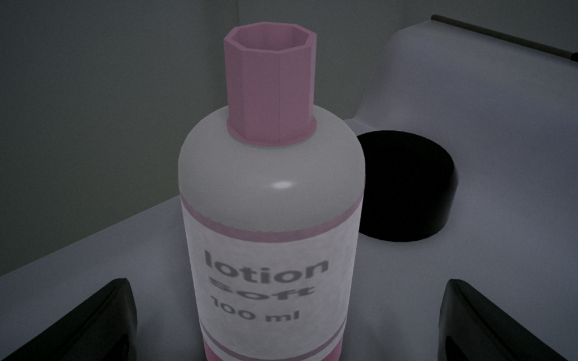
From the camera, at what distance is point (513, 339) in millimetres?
81

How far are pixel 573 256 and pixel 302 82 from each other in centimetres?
15.0

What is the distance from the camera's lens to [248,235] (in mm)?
95

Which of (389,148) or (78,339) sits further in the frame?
(389,148)

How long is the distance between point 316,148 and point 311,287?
3.2 centimetres

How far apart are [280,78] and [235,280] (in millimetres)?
46

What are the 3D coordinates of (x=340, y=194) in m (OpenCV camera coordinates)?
(0.011, 0.003, 0.097)

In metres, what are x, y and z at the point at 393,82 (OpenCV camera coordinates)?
(0.055, -0.052, 0.250)

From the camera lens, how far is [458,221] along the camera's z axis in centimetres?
20.0

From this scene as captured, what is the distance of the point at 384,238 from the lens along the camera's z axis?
0.189m

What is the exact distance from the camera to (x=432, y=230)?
0.190 metres

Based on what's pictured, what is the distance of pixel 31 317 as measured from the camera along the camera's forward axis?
150 mm

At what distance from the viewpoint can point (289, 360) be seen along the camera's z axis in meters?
0.121

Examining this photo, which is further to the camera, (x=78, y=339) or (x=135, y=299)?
(x=135, y=299)

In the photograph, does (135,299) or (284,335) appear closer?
(284,335)

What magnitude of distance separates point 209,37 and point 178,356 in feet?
0.998

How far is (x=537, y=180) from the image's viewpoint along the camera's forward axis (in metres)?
0.203
